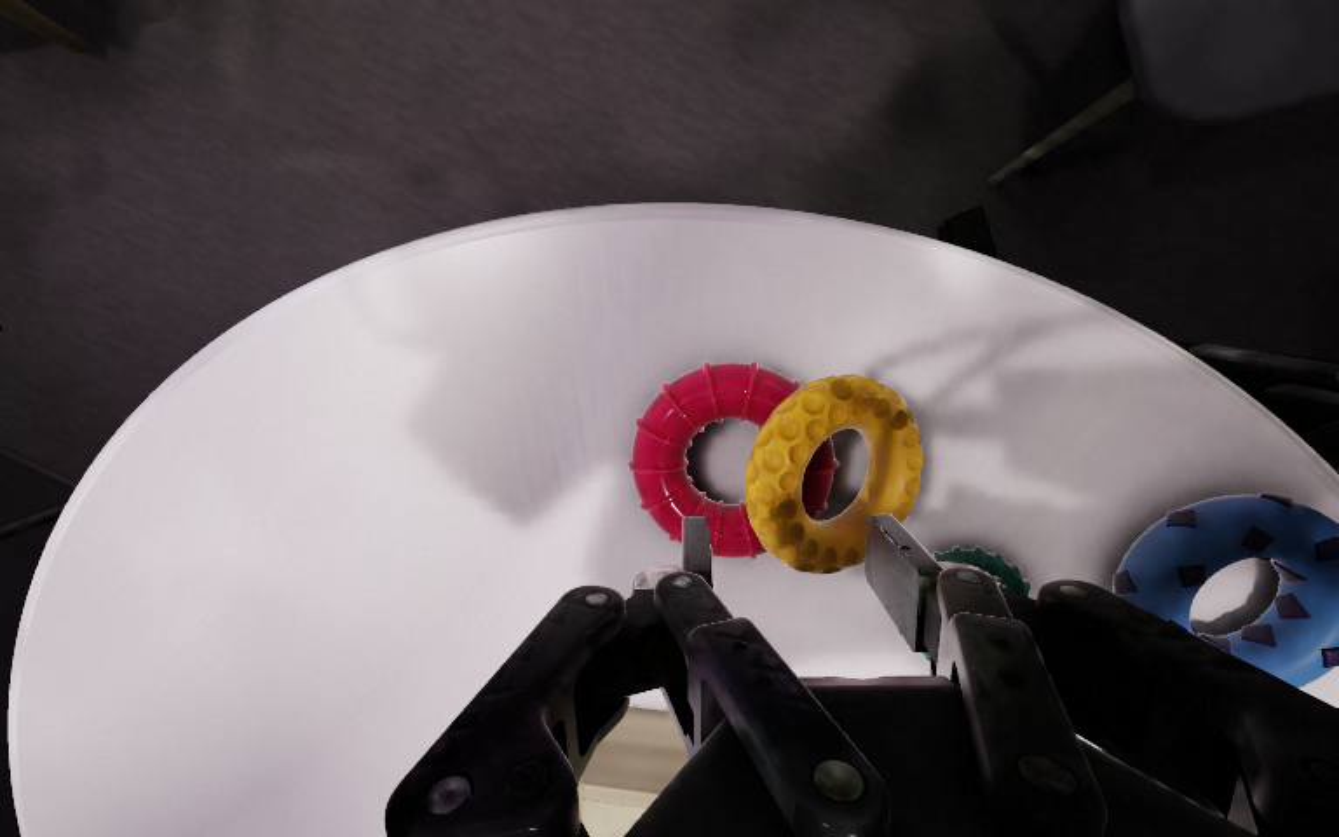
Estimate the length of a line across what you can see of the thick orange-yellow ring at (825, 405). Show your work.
Real size ≈ 8.5 cm
Opposite edges: (761, 543), (904, 401)
Size in pixels = √((904 − 761)² + (543 − 401)²) = 202 px
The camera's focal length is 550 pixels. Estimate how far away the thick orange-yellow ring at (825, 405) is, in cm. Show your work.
Distance = focal length × real size ÷ size in pixels = 550 × 8.5 ÷ 202 = 23.1 cm
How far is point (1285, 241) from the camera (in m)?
1.140
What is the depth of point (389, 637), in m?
0.315
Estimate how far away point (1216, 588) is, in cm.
26.0
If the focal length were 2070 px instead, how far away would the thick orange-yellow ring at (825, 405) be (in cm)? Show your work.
Distance = focal length × real size ÷ size in pixels = 2070 × 8.5 ÷ 202 = 87.1 cm
